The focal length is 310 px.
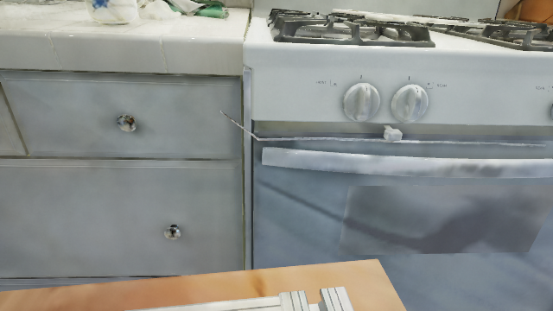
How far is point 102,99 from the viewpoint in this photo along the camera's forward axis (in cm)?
50.5

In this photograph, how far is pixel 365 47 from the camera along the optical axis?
0.450 m

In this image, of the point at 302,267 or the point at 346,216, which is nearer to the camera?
the point at 302,267

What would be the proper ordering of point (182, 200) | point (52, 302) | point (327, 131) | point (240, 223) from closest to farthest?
1. point (52, 302)
2. point (327, 131)
3. point (182, 200)
4. point (240, 223)

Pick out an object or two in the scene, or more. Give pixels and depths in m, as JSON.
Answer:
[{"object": "crumpled white cloth", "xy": [166, 13], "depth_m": 0.651}, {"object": "stove knob", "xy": [416, 100], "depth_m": 0.441}]

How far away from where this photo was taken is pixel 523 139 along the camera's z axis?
0.515 meters

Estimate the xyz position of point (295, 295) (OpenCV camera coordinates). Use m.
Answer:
(0.010, 0.075, 0.167)

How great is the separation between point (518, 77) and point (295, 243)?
45.6 cm

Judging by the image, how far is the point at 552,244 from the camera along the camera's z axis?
0.627 meters

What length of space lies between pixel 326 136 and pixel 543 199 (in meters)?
0.435

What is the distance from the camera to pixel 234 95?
0.514 m

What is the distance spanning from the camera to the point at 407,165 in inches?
18.67

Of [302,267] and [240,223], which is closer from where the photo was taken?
[302,267]

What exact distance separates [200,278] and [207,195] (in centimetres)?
39.7

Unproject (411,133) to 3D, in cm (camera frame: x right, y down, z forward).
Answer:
(21.8, -3.5, 50.1)

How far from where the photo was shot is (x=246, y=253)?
614 millimetres

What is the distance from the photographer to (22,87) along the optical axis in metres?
0.489

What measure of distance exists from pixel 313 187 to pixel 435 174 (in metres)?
0.192
